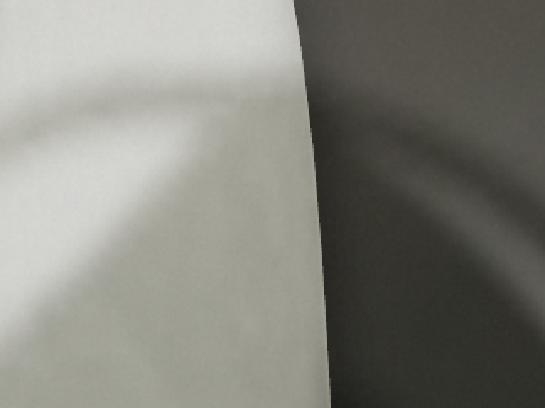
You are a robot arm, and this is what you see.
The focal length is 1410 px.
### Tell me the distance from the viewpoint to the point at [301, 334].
Around 149mm

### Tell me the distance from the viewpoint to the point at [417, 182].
Around 200mm

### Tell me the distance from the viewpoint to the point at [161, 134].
Around 157mm

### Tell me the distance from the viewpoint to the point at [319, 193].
Around 198mm

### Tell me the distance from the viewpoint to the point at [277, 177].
Around 157mm

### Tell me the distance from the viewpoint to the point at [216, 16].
Around 165mm

